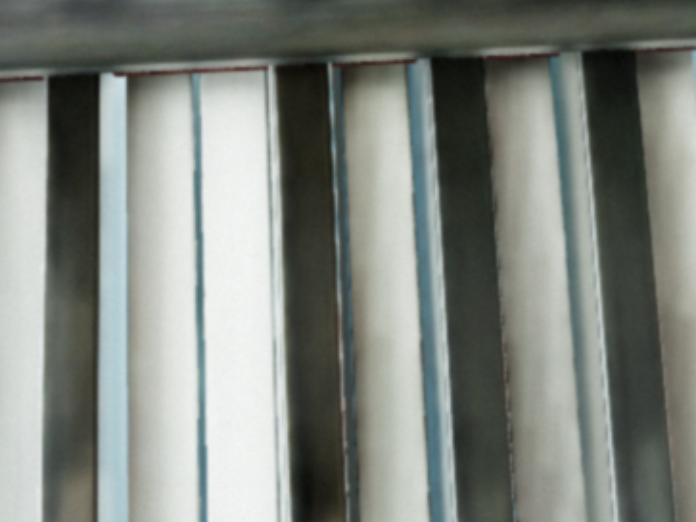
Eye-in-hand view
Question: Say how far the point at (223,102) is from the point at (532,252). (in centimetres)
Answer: 6.4 cm.

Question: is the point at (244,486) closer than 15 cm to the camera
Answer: No.

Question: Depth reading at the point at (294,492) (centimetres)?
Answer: 19.7 cm.

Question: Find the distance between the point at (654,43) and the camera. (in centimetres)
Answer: 20.6 cm.

